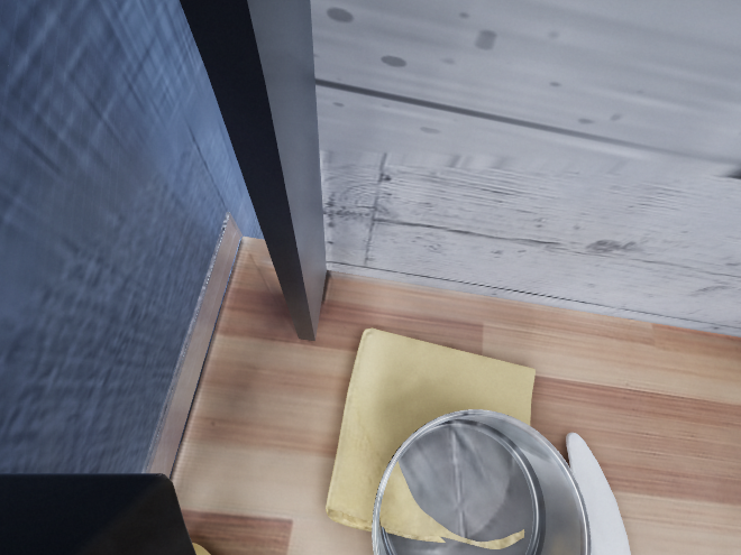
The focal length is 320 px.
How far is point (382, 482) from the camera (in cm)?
14.1
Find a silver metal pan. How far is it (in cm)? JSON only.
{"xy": [487, 477], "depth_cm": 17.3}
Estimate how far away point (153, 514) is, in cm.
1.9
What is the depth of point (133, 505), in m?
0.02
